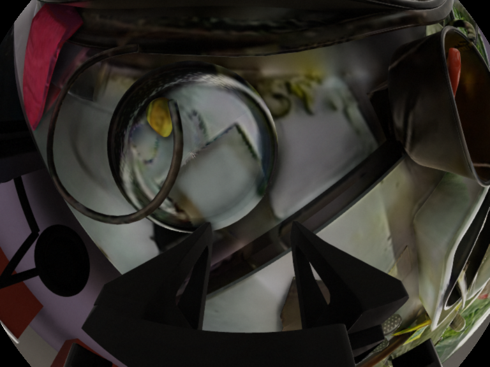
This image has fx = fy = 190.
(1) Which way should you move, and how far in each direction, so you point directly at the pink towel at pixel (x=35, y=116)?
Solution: left 11.3 inches, up 3.7 inches
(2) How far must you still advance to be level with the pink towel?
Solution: 2.8 inches
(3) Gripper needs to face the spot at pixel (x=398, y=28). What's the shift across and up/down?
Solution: right 4.1 inches, up 5.6 inches
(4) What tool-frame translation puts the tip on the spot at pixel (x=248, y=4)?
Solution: left 0.1 inches, up 5.6 inches, forward 1.9 inches
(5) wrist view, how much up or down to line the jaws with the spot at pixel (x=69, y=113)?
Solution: up 3.2 inches
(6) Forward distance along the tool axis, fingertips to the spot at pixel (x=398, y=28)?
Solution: 1.2 inches
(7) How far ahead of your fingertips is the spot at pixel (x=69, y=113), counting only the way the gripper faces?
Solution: 3.1 inches
